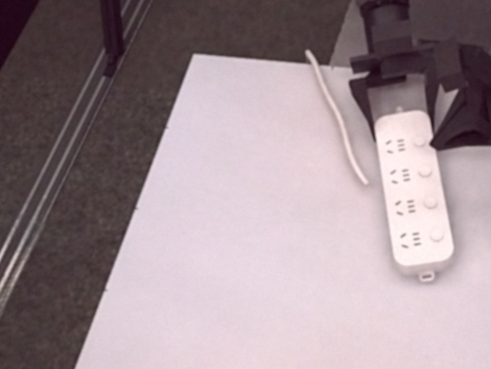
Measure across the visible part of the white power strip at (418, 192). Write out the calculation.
Actual size ≈ 6.7 cm
Edge pixels: (384, 198), (442, 189)
Size in the image = √((442 − 384)² + (198 − 189)²) = 59 px
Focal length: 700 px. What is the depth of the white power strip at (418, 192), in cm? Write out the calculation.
Distance = focal length × actual size / size in the image = 700 × 6.7 / 59 = 79.5 cm
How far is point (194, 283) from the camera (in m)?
0.850
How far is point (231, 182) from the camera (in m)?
0.899
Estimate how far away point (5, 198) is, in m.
1.764
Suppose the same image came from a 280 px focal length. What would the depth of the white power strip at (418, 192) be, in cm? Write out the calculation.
Distance = focal length × actual size / size in the image = 280 × 6.7 / 59 = 31.8 cm
